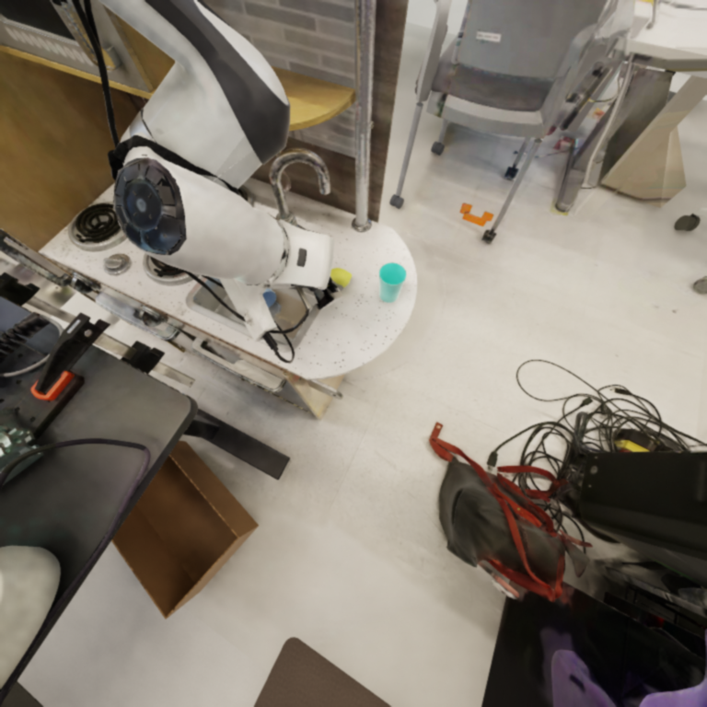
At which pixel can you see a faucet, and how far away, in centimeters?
(275, 168), 45.4 centimeters

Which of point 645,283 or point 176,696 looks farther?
point 645,283

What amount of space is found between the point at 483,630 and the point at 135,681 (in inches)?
38.17

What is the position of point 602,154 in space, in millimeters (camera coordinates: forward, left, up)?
(1564, -1353, 1083)

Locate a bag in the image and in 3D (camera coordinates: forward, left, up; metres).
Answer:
(489,523), at (0.627, -0.296, -0.370)

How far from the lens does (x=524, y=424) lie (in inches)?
40.67

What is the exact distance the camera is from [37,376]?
35.1 centimetres

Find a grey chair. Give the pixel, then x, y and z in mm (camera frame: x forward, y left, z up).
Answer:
(533,64), at (755, -472, 757)

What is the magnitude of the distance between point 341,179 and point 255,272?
0.39 metres

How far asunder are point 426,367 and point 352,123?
0.83 m

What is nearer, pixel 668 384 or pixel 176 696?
pixel 176 696

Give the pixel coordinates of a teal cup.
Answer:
(391, 287)

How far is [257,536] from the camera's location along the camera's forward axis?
90.7 centimetres

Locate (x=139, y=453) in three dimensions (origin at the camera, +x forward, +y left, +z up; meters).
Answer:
(0.330, 0.245, -0.115)

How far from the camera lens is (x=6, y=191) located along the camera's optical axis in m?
0.54

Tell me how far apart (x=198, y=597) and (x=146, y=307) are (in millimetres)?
857

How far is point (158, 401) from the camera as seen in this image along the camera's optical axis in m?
0.35

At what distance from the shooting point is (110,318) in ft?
3.91

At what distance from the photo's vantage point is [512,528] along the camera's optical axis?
61.9 cm

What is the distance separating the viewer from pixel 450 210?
4.639ft

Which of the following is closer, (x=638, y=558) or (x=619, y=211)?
(x=638, y=558)
